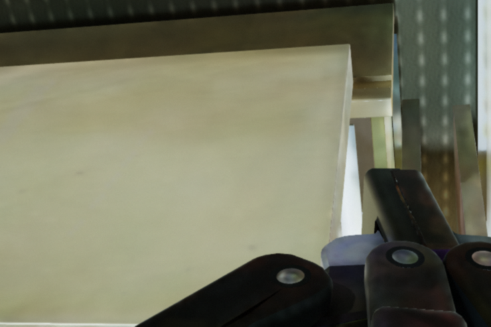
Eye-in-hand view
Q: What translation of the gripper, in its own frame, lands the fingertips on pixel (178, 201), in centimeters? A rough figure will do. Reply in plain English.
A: The fingertips will meet pixel (178, 201) after a gripper-frame move of 5 cm to the left, 3 cm down and 8 cm forward.
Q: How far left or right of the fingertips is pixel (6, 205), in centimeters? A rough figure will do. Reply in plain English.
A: The left/right displacement of pixel (6, 205) relative to the tool tip is 11 cm to the left.
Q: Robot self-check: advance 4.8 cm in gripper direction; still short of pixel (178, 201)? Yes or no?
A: Yes.
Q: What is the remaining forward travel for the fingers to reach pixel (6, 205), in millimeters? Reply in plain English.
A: Along the gripper's pointing direction, pixel (6, 205) lies ahead of the fingertips by 91 mm.
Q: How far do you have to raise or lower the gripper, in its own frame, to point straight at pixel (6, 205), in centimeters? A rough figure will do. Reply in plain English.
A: The TCP, moving up or down in the gripper's frame to center on pixel (6, 205), needs to go 4 cm down.
